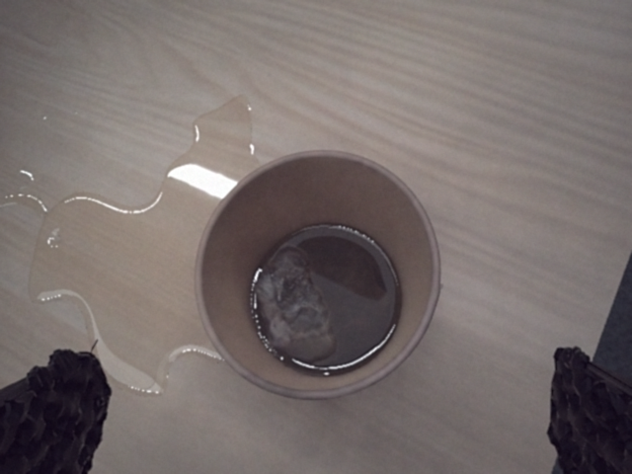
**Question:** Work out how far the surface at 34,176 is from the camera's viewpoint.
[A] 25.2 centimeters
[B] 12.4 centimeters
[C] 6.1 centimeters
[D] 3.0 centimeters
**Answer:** A

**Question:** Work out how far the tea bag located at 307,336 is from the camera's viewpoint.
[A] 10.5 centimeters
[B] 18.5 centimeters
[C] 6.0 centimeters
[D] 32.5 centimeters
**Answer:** B

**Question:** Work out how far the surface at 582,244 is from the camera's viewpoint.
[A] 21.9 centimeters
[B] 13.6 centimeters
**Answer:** A

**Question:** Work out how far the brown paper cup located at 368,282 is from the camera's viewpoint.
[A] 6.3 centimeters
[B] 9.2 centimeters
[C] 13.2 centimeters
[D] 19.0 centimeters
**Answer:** D

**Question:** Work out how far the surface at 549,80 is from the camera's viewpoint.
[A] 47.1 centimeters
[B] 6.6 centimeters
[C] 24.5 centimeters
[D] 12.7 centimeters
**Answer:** C

